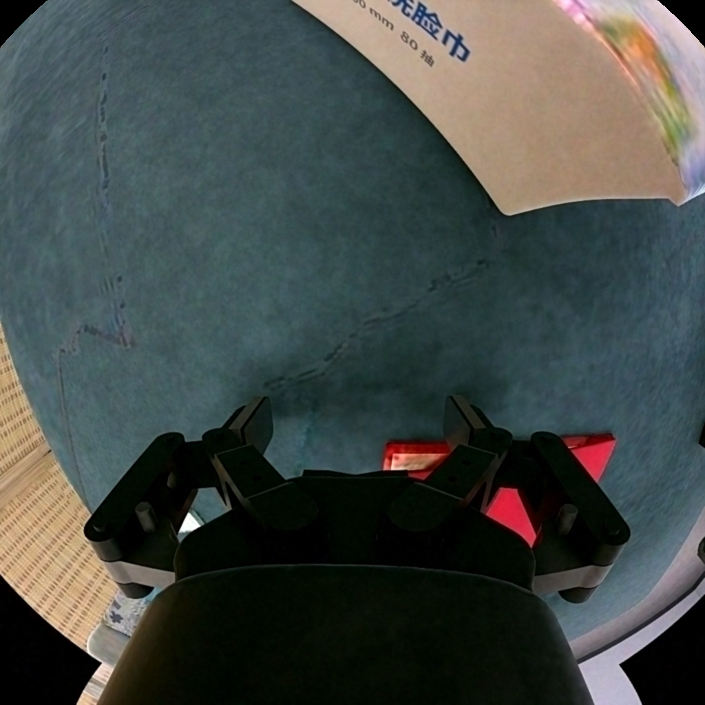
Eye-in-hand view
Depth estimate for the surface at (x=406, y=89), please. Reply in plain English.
The photo places the surface at (x=406, y=89) at a depth of 11 centimeters.
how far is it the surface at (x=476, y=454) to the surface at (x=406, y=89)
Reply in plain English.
Straight-line distance, the surface at (x=476, y=454) to the surface at (x=406, y=89): 15 centimeters.
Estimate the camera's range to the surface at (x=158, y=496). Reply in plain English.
The z-distance from the camera to the surface at (x=158, y=496) is 8 centimeters.
